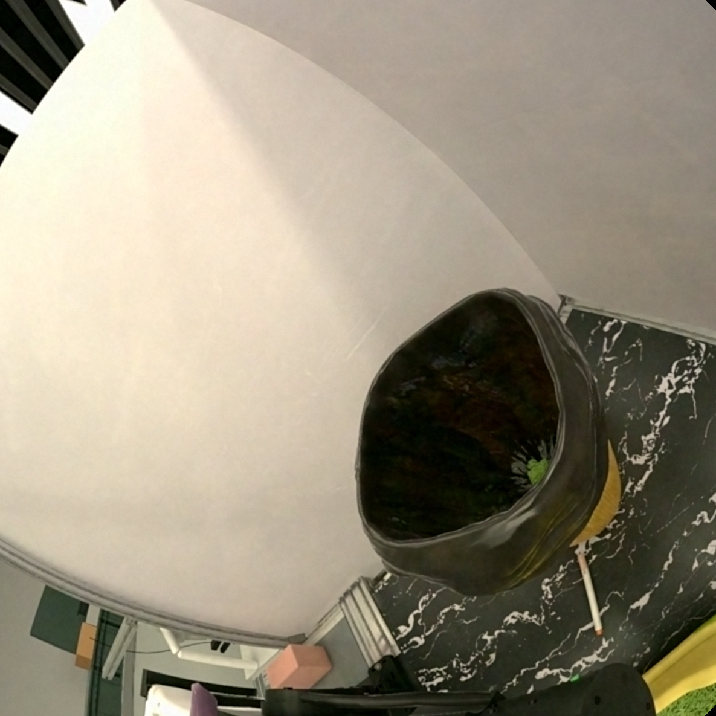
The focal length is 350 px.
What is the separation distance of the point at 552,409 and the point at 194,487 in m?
0.565

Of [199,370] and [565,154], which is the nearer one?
[565,154]

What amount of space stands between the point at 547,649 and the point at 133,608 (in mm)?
762

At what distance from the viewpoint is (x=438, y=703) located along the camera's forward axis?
0.258 ft

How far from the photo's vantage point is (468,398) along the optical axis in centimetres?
47.3

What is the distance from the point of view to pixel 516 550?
0.654 ft

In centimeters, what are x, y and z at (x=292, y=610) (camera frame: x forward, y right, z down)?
(63.8, -14.5, 57.4)

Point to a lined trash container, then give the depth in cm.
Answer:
[431,498], 40.7 cm

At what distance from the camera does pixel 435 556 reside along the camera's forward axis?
23.8 cm

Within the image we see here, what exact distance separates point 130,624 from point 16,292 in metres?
0.702

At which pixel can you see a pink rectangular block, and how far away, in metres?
(292,673), 0.505 metres

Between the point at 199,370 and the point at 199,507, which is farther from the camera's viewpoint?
the point at 199,507

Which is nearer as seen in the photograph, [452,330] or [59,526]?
[452,330]

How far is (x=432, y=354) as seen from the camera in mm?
429

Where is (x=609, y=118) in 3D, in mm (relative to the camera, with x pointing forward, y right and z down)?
(208, 235, -219)

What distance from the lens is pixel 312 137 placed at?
1.361 feet

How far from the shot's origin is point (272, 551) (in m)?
0.575

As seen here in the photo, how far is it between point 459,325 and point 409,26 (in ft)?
1.126

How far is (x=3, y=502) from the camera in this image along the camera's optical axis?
36.9cm
